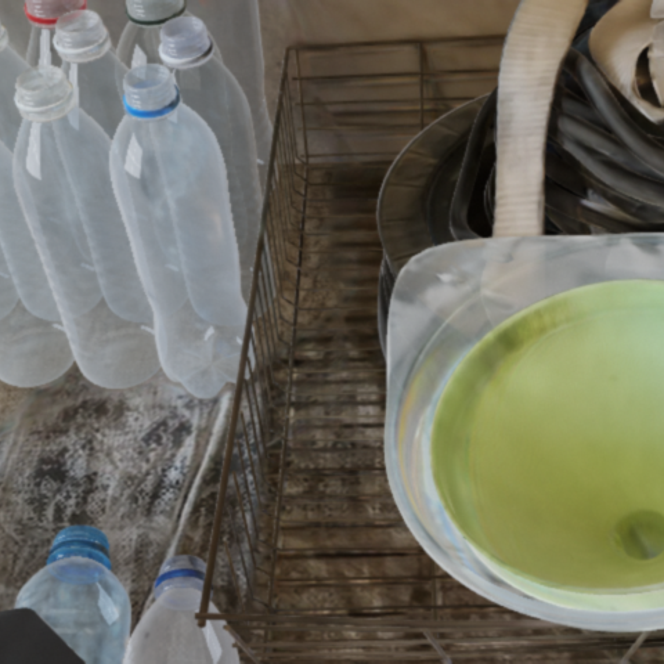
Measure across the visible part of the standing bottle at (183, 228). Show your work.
Real size ~ 5.9 cm
Endpoints: (130, 242), (232, 217)
Size in pixels = sqrt((232 - 130)**2 + (242 - 217)**2) = 105 px
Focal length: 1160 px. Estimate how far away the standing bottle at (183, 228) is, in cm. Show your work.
Distance = focal length * real size / size in pixels = 1160 * 5.9 / 105 = 65.2 cm
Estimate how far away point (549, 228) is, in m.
0.65
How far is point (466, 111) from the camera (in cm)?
77.9
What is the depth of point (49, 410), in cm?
75.2
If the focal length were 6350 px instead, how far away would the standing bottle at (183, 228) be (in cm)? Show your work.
Distance = focal length * real size / size in pixels = 6350 * 5.9 / 105 = 356.8 cm
